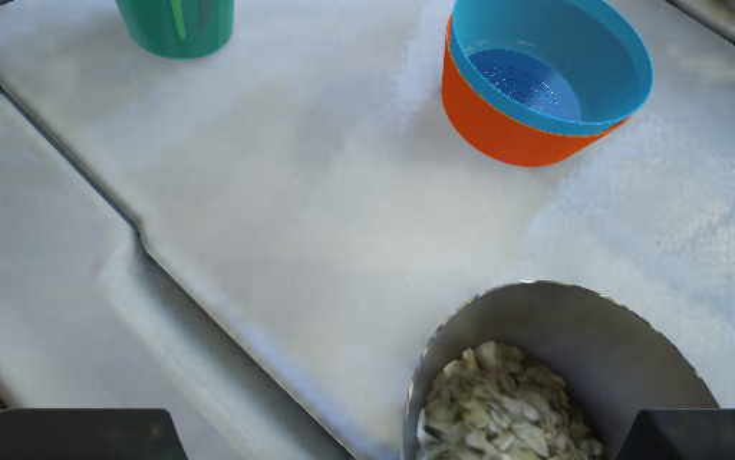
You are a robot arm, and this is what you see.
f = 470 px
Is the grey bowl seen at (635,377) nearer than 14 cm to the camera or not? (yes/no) No.
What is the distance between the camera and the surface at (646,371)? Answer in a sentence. The camera is 19.4 cm from the surface at (646,371).
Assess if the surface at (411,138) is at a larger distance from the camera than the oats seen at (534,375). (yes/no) Yes.
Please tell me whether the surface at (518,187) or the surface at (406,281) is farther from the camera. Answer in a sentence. The surface at (518,187) is the farther one.
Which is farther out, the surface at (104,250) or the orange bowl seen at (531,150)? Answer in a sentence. That would be the orange bowl seen at (531,150).
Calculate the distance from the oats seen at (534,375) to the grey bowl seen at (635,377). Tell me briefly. Best guess: 4.0 cm.
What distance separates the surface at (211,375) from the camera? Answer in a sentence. That's 21.5 cm.
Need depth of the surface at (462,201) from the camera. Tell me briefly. Approximately 27.7 cm.
